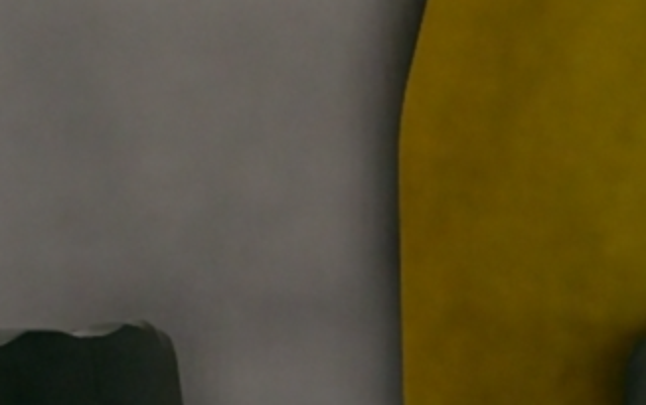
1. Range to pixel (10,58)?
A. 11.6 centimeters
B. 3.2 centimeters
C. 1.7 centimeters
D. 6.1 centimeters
A
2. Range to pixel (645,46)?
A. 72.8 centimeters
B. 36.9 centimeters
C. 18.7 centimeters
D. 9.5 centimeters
D
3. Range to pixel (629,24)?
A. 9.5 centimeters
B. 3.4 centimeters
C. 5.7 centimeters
A
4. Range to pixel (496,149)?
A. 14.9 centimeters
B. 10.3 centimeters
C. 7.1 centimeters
B
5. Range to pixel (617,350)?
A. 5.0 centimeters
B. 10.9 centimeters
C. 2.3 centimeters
B
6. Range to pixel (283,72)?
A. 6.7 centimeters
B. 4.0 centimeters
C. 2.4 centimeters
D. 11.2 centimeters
D
